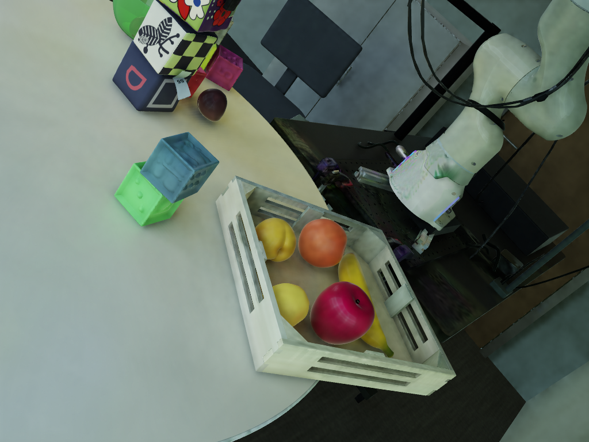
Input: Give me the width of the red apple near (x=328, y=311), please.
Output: 8.2 cm
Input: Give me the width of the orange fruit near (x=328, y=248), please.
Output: 6.9 cm
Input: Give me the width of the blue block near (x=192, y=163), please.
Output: 7.5 cm
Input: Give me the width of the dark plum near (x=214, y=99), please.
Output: 5.1 cm
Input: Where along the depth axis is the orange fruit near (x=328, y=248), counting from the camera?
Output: 78.7 cm
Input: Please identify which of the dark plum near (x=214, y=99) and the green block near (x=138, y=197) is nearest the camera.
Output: the green block
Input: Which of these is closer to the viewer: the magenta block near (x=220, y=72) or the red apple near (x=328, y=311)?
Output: the red apple
